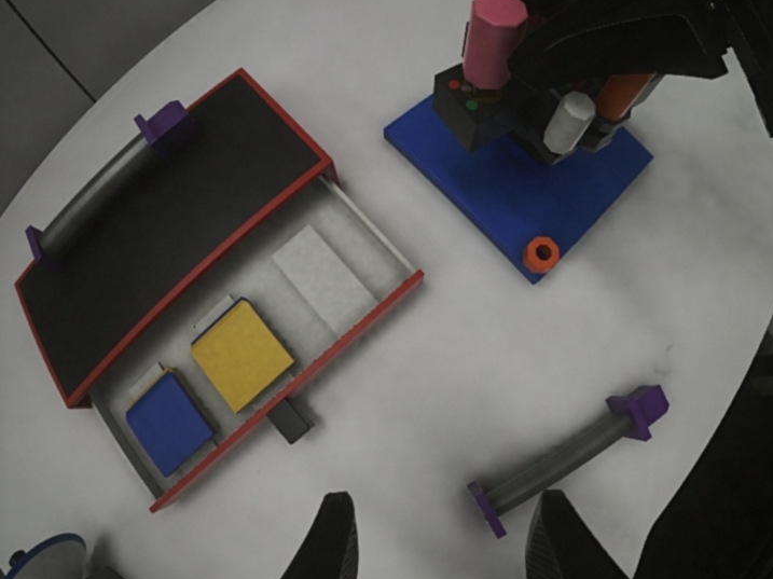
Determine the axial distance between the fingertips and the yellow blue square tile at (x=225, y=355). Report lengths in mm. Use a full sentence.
Ignoring sideways offset, the yellow blue square tile at (x=225, y=355) is ahead of the fingertips along the gripper's pointing direction by 142 millimeters.
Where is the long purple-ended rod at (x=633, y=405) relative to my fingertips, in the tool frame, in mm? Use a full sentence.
The hand-frame displacement from the fingertips to the long purple-ended rod at (x=633, y=405) is 123 millimeters right, 62 millimeters down and 124 millimeters forward.
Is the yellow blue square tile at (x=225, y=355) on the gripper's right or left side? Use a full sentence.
For alignment with the yellow blue square tile at (x=225, y=355), the direction of travel is left.
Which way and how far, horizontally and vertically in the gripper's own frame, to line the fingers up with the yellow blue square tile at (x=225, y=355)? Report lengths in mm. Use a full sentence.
To center the yellow blue square tile at (x=225, y=355) on the tool axis, the gripper moves 118 millimeters left and 36 millimeters down.
